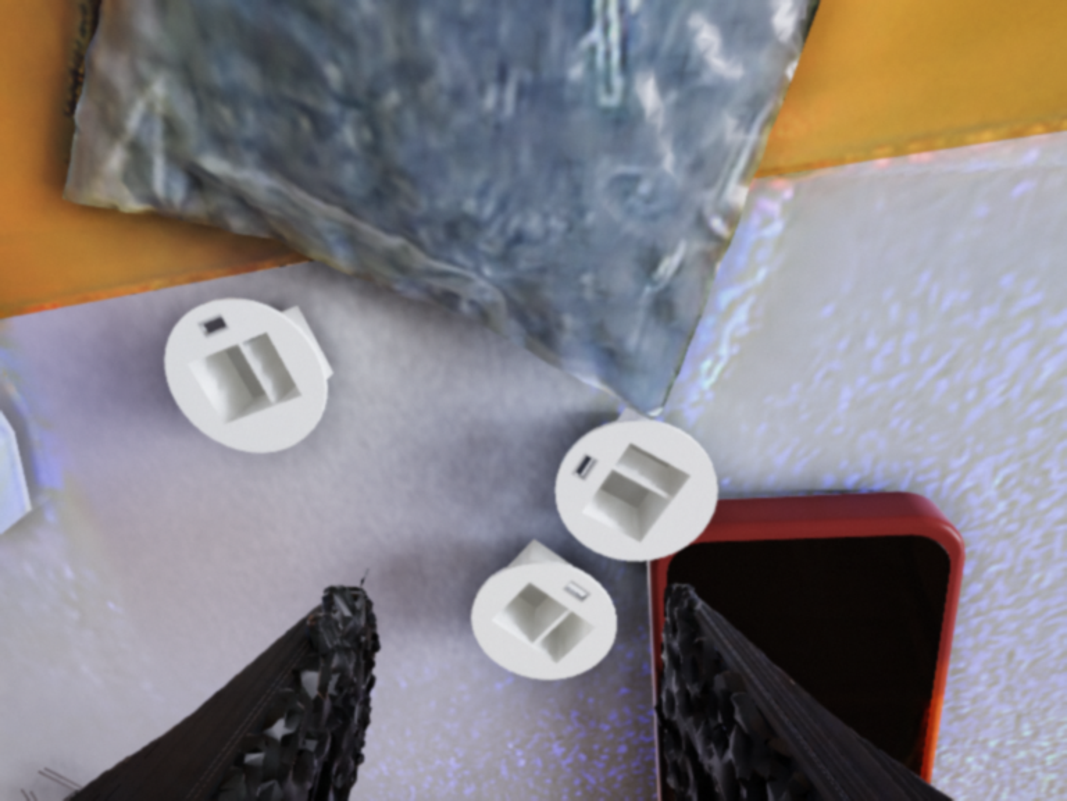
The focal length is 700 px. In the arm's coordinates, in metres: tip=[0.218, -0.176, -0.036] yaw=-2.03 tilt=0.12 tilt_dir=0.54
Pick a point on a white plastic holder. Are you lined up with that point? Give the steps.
White plastic holder: pixel (238, 384)
Where the gripper would land: (546, 430)
Error right in the picture ≈ -0.067 m
Error up in the picture ≈ 0.009 m
Picture right, in the arm's axes = (cos(yaw), sin(yaw)) = (cos(-2.03), sin(-2.03)) = (-0.443, -0.896)
Picture up, in the arm's axes = (-sin(yaw), cos(yaw)) = (0.896, -0.443)
Move = error right * picture right + error up * picture up = -0.067 * (-0.443, -0.896) + 0.009 * (0.896, -0.443) = (0.038, 0.056) m
New position = tip + move = (0.218, -0.176) + (0.038, 0.056) = (0.256, -0.120) m
Distance to move = sqrt(0.038^2 + 0.056^2) = 0.068 m
Lined up (within 0.02 m)? 0.068 >= 0.02, so no
